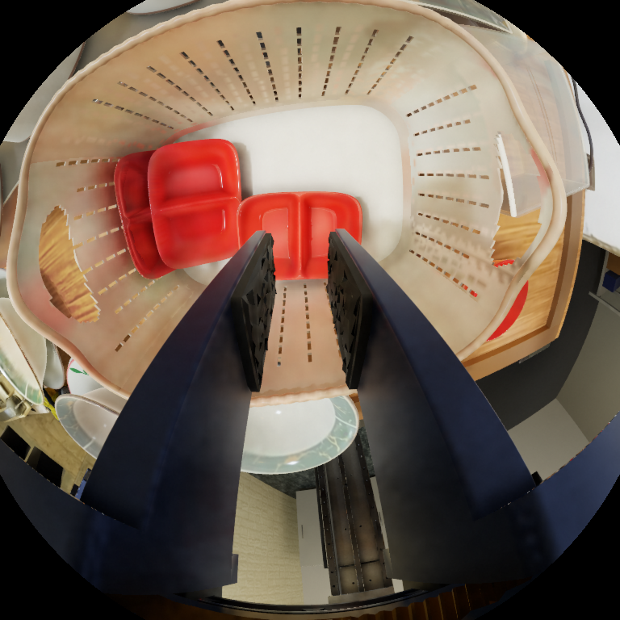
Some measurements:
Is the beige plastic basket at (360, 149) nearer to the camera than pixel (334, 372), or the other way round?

pixel (334, 372)

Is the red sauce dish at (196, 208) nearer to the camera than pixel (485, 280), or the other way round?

pixel (485, 280)

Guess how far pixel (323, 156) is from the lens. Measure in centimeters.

about 14.7 centimeters

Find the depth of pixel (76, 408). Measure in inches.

about 6.3 inches

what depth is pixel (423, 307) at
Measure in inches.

about 5.3 inches

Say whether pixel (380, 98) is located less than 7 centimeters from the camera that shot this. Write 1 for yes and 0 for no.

0

